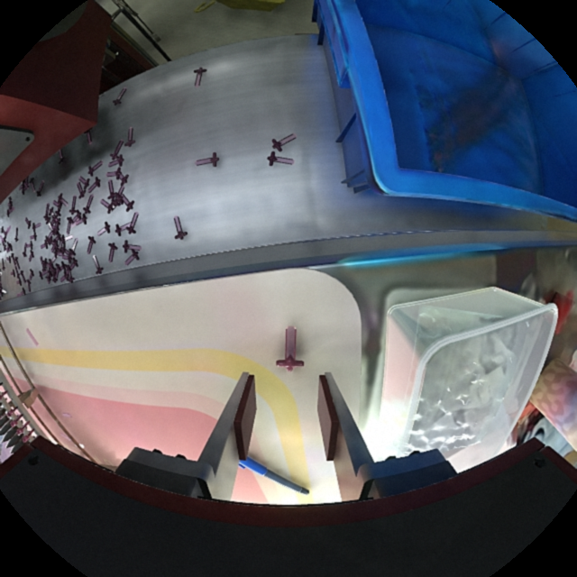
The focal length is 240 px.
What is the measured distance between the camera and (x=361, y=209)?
26.6 cm

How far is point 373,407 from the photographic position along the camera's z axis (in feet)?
0.567

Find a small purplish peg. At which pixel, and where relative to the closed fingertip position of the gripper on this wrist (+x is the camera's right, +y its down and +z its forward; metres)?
[290,361], offset (0.002, -0.011, 0.024)

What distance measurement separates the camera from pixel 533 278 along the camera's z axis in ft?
0.457

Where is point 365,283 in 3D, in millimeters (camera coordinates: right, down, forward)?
(47, -3, 142)

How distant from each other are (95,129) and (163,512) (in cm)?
43.4

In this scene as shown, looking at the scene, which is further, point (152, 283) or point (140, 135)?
point (140, 135)

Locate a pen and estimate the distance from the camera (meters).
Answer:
(249,464), 0.178 meters

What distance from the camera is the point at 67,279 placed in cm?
28.7

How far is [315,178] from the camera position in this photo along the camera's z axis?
0.840 ft

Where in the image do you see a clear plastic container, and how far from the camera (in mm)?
(409,355), 106 mm

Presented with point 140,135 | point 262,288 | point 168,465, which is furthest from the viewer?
point 140,135

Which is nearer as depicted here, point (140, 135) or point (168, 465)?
point (168, 465)

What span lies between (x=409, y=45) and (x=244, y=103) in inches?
10.15

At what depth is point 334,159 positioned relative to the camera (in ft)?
0.817

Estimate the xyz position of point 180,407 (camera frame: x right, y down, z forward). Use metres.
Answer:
(-0.090, 0.099, 0.171)

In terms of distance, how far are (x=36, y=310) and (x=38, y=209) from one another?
28.1 centimetres

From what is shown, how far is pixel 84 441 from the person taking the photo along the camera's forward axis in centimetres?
20.9

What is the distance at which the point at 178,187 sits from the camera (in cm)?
25.8

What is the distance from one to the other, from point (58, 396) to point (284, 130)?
1.410ft
